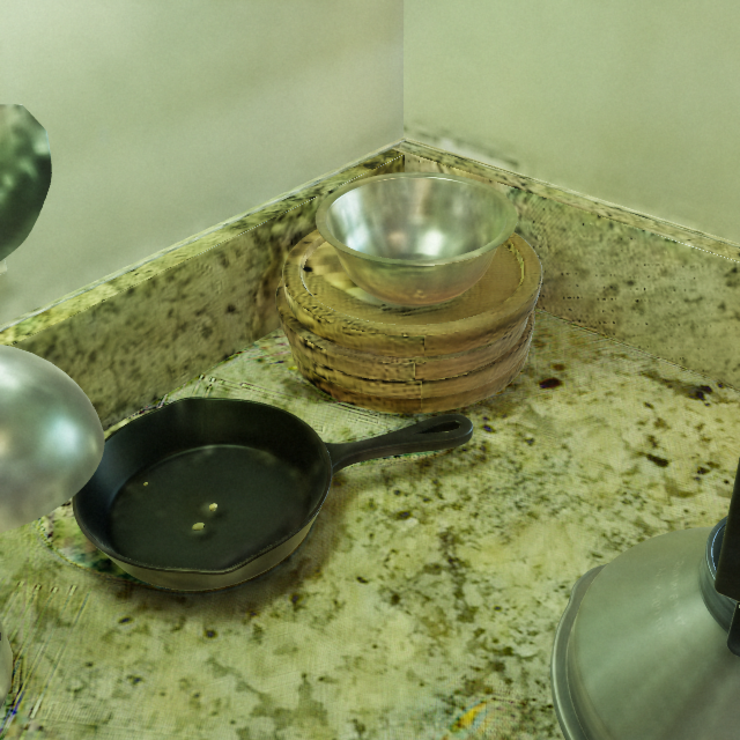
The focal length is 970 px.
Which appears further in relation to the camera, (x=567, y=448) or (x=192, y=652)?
(x=567, y=448)

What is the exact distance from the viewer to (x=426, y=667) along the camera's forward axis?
521 mm

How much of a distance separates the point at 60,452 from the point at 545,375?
0.467 metres

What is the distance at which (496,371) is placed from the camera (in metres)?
0.688

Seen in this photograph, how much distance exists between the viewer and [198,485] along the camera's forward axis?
63.6 centimetres

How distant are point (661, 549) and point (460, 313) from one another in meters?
0.353

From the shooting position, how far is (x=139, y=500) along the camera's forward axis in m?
0.625

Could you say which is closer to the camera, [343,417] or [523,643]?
[523,643]

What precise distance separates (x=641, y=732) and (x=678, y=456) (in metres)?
0.394

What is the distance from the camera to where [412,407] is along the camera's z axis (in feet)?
2.271

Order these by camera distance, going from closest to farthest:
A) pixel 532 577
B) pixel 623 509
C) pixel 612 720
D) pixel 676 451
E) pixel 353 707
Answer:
pixel 612 720, pixel 353 707, pixel 532 577, pixel 623 509, pixel 676 451

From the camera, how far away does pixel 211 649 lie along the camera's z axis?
53.4 cm

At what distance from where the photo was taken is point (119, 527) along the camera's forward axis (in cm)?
60.5

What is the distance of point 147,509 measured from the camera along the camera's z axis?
0.618m

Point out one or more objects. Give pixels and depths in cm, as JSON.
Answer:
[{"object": "bowl", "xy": [378, 235], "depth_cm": 72.7}, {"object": "small black frying pan", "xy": [230, 503], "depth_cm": 62.1}]

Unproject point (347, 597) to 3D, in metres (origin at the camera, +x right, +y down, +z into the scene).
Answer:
(-0.013, 0.132, 0.562)

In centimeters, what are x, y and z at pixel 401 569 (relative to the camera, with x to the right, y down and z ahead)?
(1.9, 11.9, 57.9)

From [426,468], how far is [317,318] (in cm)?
12.6
